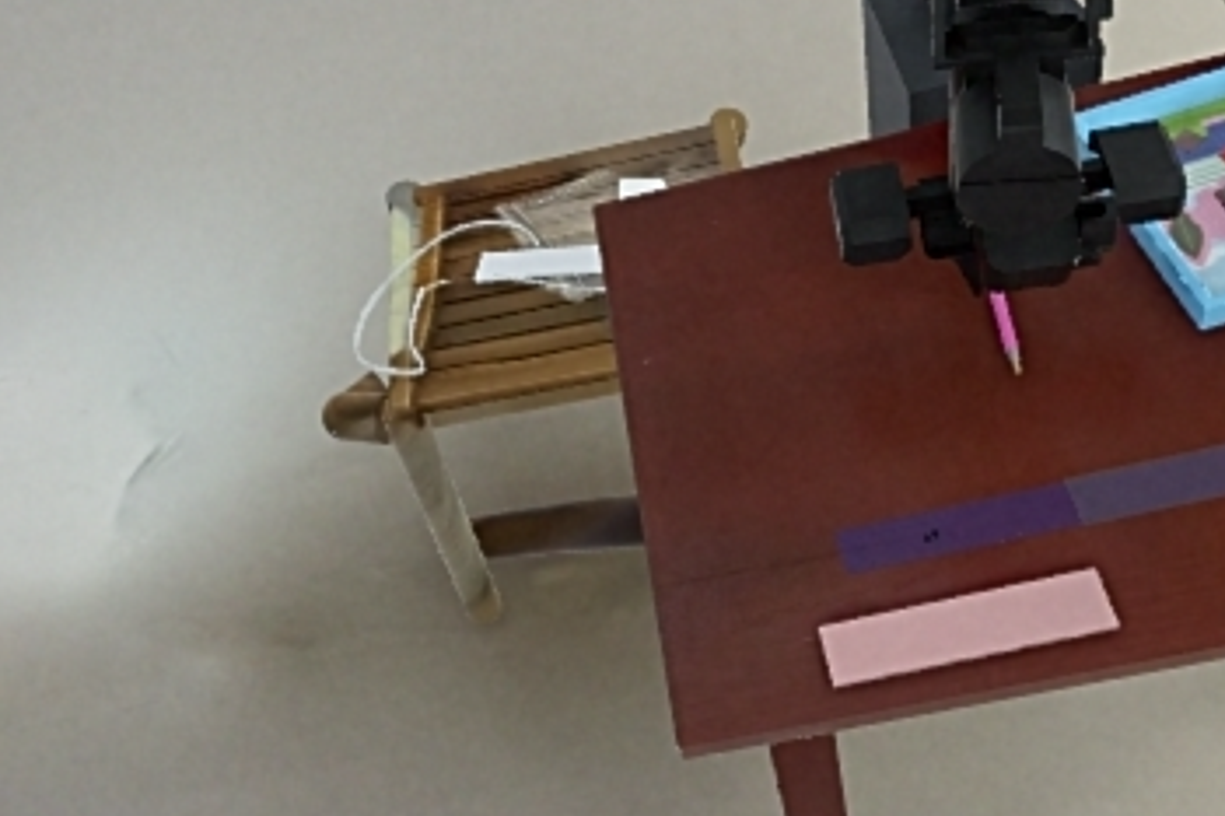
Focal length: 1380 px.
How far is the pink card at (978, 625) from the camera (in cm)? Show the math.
Physical size ≈ 14.8 cm
Edges: (826, 658), (1105, 598)
Size in the image = √((1105 - 826)² + (658 - 598)²) = 285 px
Depth = focal length · physical size / size in the image = 1380 · 14.8 / 285 = 71.7 cm
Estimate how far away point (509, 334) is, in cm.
142.5
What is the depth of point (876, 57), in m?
1.096
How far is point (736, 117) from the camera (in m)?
1.551
